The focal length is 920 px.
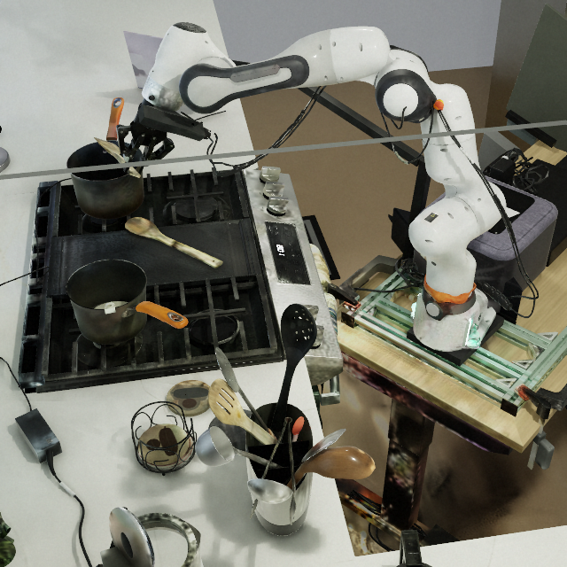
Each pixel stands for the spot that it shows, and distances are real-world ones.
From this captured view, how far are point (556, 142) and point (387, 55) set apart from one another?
1.290 metres

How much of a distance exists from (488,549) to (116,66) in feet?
6.972

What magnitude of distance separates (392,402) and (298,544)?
2.488 ft

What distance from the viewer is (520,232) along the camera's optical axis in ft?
7.328

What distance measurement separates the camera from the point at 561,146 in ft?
9.644

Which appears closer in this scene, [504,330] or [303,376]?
[303,376]

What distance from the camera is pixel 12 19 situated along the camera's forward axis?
134.01 inches

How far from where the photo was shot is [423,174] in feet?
7.405

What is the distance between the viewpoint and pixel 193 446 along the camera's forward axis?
1.774 meters

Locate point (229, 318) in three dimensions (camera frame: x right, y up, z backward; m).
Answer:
(-0.124, -0.080, -2.089)

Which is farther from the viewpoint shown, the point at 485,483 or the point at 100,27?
the point at 100,27

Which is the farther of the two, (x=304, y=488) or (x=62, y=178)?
(x=62, y=178)

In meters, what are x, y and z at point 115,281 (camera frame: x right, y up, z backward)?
(-0.374, 0.005, -2.037)

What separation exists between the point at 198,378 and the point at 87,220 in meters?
0.686

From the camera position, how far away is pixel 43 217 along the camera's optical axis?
2373 millimetres

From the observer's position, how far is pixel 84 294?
6.614ft

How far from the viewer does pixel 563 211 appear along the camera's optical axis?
258.8cm
